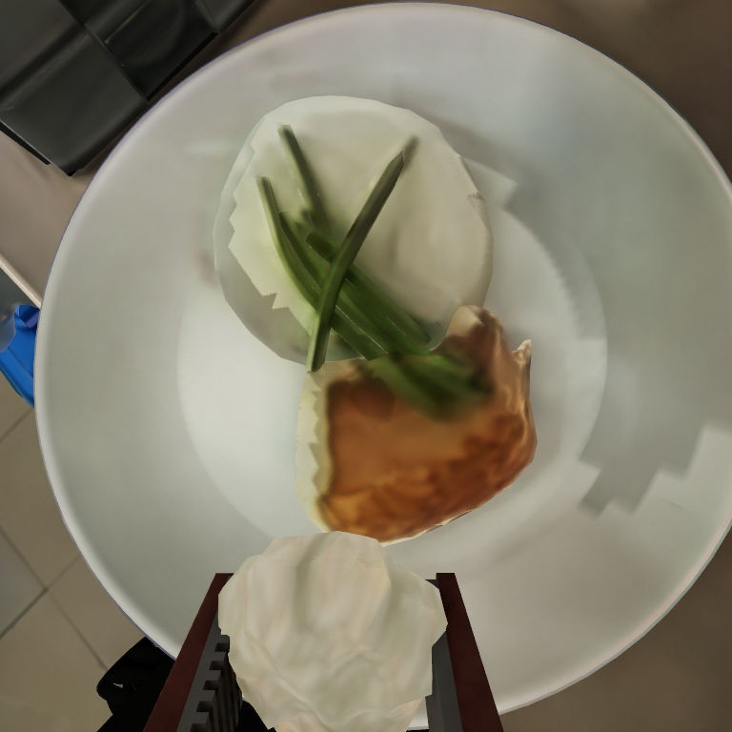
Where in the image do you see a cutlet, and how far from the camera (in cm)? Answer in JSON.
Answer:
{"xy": [403, 480], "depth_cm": 19.7}

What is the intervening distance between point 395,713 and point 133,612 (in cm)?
13.3

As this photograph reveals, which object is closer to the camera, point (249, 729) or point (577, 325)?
point (577, 325)

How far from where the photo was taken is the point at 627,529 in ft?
0.645

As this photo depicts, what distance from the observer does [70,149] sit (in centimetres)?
28.3

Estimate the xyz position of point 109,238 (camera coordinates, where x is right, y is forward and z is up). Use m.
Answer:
(-0.104, 0.244, 0.052)

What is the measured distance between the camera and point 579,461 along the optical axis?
0.221m

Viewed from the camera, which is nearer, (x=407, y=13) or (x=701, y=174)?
(x=701, y=174)

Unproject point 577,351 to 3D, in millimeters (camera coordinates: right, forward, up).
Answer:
(82, 234, 6)

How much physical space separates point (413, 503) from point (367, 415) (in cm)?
3.3

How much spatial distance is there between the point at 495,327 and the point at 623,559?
0.085 meters

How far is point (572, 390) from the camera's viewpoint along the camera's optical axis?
23.2 cm

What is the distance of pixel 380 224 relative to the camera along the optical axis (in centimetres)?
21.7

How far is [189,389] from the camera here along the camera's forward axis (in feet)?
0.835

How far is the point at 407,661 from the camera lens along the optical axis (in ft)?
0.339

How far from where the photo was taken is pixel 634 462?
20.6 centimetres

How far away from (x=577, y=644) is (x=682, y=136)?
172mm

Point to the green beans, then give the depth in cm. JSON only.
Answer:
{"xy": [389, 333], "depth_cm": 20.3}

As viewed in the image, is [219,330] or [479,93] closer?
[479,93]
